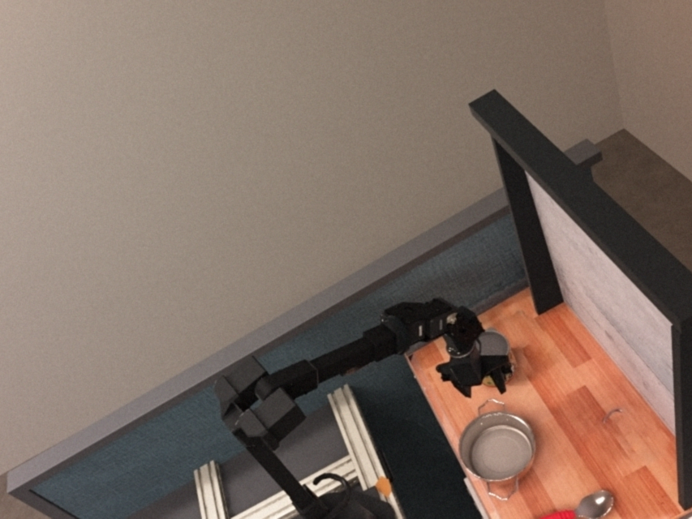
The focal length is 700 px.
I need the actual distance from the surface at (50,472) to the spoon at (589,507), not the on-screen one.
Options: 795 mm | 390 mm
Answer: 795 mm
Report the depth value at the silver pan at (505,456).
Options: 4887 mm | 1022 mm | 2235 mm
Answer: 1022 mm
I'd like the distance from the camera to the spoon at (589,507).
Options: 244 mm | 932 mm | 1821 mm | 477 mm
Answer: 932 mm
